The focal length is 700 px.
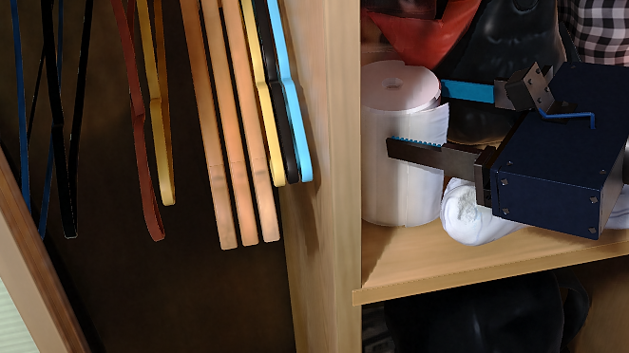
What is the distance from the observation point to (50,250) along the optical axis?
0.950 meters

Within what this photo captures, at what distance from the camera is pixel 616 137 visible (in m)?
0.483

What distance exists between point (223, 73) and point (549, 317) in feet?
1.928

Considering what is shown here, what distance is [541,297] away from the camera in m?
0.912

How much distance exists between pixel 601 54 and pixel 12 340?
638mm

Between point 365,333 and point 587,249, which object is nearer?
point 587,249

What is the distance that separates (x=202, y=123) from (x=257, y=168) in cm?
5.7

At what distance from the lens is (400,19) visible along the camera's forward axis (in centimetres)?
59.4

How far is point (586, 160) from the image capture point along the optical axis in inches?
18.45

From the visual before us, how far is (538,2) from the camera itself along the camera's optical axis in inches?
24.50

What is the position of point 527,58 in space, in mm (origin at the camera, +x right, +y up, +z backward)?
(193, 107, -637)

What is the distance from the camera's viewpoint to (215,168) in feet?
1.820

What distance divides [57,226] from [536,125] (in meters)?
0.802

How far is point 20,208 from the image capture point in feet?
1.272

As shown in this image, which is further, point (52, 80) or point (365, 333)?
point (365, 333)

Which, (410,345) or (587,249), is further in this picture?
(410,345)

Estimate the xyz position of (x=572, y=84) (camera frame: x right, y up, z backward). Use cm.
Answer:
(20.1, 7.1, -54.8)

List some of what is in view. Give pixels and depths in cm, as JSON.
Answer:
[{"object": "yellow hanger", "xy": [164, 176], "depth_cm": 52.4}, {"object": "dark red hanger", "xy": [119, 13], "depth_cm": 57.5}, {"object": "wooden hanger", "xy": [202, 85], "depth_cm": 56.7}, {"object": "black hanger", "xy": [71, 230], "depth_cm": 51.1}, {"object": "blue hanger", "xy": [22, 130], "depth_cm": 53.9}]
